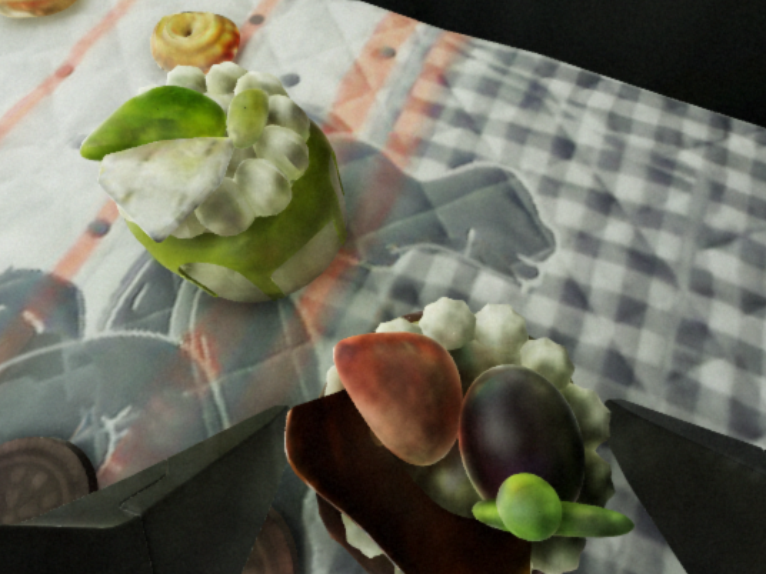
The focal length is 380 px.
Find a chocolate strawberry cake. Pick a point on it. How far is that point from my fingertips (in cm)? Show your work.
Where the fingertips would meet: pixel (447, 421), depth: about 10.6 cm
Chocolate strawberry cake: pixel (448, 519), depth: about 6.6 cm
Forward = object depth - fingertip depth = 6.6 - 10.6 = -4.0 cm
Right of the fingertips: about -0.4 cm
Down from the fingertips: about 0.5 cm
Straight-line distance = sqrt(forward^2 + right^2 + down^2) = sqrt((-4.0)^2 + (-0.4)^2 + 0.5^2) = 4.1 cm
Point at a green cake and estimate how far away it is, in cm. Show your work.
Pixel: (280, 212)
Edge pixels: (147, 251), (307, 116)
Span in pixels = sqrt((307 - 147)^2 + (251 - 116)^2) = 209 px
True span: about 6.0 cm
Distance from the camera = focal length * true span / span in pixels = 380 * 6.0 / 209 = 10.9 cm
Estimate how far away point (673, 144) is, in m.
0.16
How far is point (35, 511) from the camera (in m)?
0.11
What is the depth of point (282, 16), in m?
0.19
